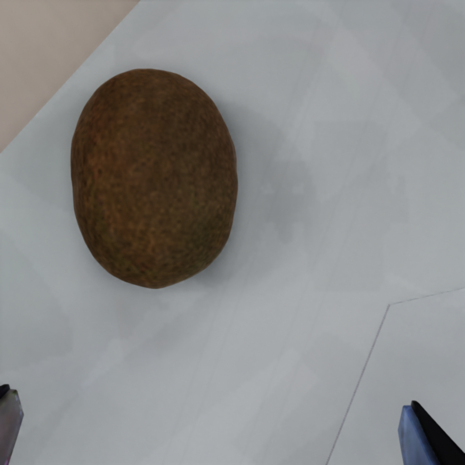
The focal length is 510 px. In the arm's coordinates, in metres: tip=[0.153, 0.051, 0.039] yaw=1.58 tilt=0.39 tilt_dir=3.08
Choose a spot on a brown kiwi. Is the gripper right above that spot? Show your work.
Brown kiwi: pixel (134, 157)
Spot straight below the gripper: (225, 306)
Gap right in the picture ≈ -0.024 m
Gap up in the picture ≈ 0.056 m
Picture right, in the arm's axes = (cos(yaw), sin(yaw)) = (cos(1.58), sin(1.58)) = (-0.009, 1.000)
Picture up, in the arm's axes = (-sin(yaw), cos(yaw)) = (-1.000, -0.009)
Move = gap right × picture right + gap up × picture up = -0.024 × (-0.009, 1.000) + 0.056 × (-1.000, -0.009) = (-0.056, -0.025) m
Target = tip + move = (0.153, 0.051) + (-0.056, -0.025) = (0.097, 0.026) m
Distance to move = √((-0.056)² + (-0.025)²) = 0.061 m
Lined up (within 0.02 m)? 0.061 ≥ 0.02, so no
